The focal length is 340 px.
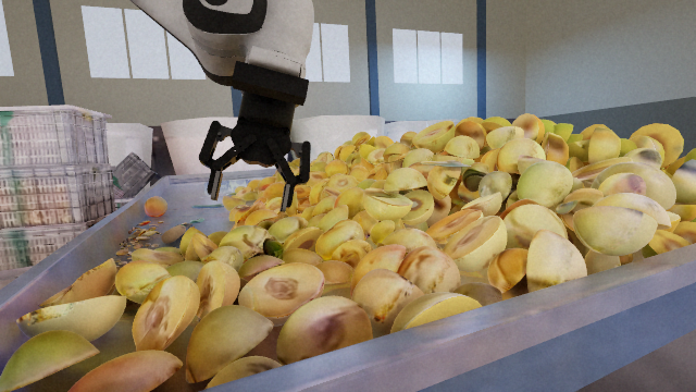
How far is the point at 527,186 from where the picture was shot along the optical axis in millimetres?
362

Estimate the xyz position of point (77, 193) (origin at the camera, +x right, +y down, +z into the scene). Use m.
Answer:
(-1.217, -0.012, 1.539)

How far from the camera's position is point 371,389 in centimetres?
14.5

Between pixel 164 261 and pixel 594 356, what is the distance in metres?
0.410

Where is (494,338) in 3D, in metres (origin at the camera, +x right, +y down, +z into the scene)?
(0.074, 0.072, 0.174)

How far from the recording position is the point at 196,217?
2.793ft

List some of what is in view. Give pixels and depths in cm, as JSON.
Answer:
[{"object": "stacked white crate", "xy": [35, 135], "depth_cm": 148.5}]

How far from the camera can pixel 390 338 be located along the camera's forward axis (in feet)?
0.550

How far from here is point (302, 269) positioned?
0.992 ft

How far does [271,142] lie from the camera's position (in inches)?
18.45

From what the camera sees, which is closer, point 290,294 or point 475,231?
point 290,294

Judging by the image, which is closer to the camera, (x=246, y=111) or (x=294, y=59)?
(x=294, y=59)

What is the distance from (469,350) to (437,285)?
90 millimetres

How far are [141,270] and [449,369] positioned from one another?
25.1 cm

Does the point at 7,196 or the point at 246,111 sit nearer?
the point at 246,111

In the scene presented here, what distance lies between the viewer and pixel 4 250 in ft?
4.940

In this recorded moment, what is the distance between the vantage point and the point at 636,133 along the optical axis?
481mm

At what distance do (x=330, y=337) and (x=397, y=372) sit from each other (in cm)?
6.9
